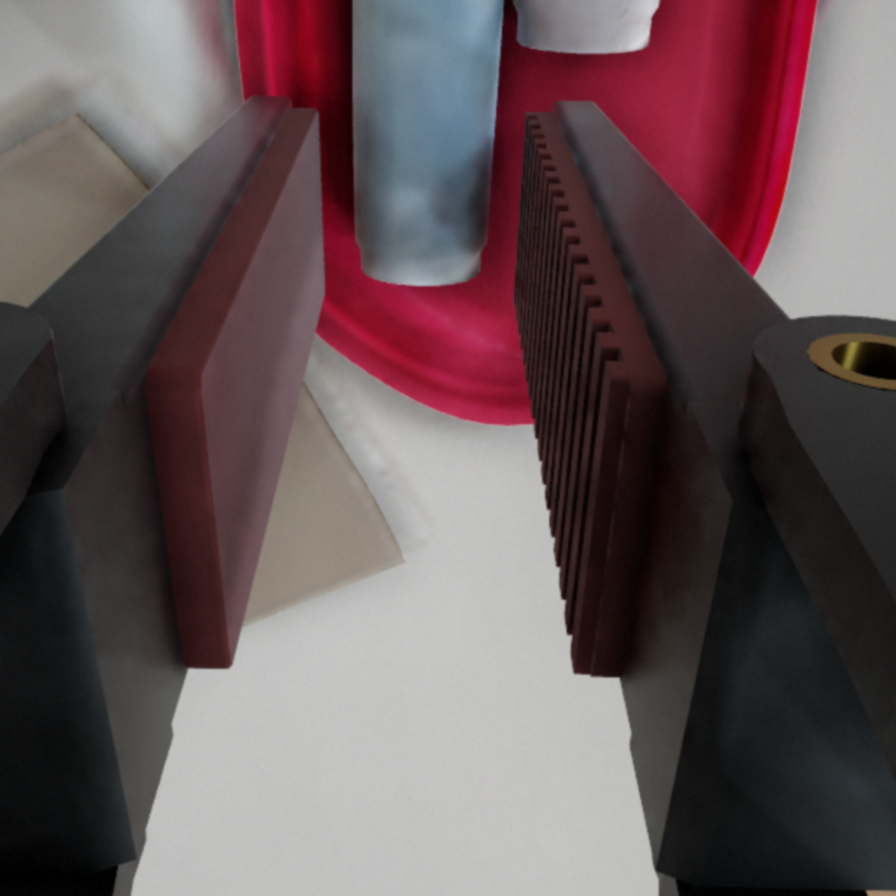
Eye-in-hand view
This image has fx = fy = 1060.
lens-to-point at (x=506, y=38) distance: 12 cm
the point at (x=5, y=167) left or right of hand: left
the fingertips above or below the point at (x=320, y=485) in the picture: above
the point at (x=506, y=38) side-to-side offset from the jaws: right 1 cm
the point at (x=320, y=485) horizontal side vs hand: left
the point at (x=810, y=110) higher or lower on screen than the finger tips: higher
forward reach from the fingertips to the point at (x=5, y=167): 1 cm
